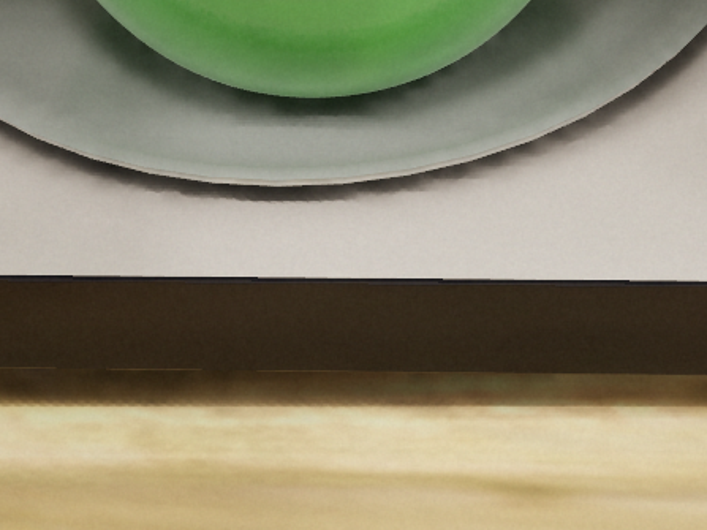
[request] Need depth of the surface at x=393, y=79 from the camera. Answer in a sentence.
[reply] The range from the camera to the surface at x=393, y=79 is 893mm.
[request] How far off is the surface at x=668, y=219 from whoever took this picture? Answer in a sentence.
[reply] The surface at x=668, y=219 has a depth from the camera of 884mm.
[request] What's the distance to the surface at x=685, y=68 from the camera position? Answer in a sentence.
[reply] From the viewpoint of this photo, the surface at x=685, y=68 is 921mm away.
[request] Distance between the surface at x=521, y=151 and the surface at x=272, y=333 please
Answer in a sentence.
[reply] The surface at x=521, y=151 and the surface at x=272, y=333 sit about 76mm from each other.
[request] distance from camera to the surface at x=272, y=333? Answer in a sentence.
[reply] The z-distance from the camera to the surface at x=272, y=333 is 889mm.
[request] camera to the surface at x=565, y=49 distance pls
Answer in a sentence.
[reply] The distance from the camera to the surface at x=565, y=49 is 923mm.
